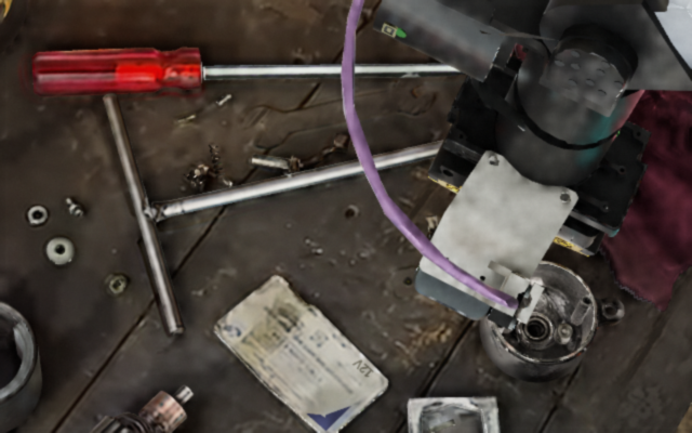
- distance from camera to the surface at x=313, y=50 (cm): 117
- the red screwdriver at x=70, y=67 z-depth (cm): 113
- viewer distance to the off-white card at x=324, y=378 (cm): 108
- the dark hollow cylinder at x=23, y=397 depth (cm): 103
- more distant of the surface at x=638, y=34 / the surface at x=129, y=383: surface at x=129, y=383
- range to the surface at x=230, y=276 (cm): 111
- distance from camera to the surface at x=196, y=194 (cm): 113
